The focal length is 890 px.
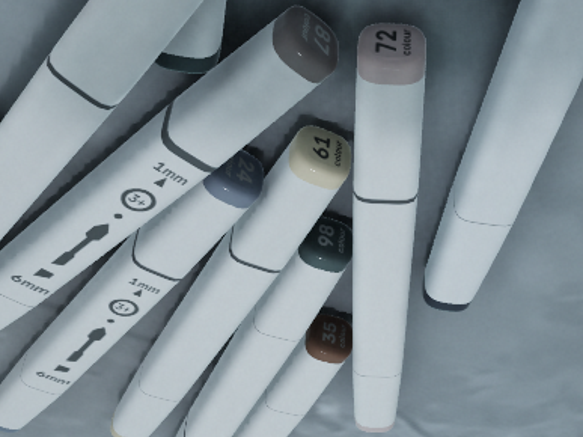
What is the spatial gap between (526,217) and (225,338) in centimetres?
8.6

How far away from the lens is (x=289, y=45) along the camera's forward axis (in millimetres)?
163

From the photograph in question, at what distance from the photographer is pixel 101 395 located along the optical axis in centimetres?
30.4

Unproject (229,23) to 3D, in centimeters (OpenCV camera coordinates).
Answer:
(-1.2, -3.8, 17.7)

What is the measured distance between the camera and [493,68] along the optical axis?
179 mm

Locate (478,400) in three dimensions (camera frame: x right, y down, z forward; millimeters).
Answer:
(61, 60, 287)

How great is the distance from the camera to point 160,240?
8.31 inches

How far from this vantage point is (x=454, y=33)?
0.17m

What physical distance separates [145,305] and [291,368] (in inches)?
1.92

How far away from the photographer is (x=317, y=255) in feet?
0.69

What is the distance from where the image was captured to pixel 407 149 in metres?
0.18

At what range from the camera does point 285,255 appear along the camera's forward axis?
21.1 cm

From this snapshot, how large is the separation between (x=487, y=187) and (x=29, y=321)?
0.15 m
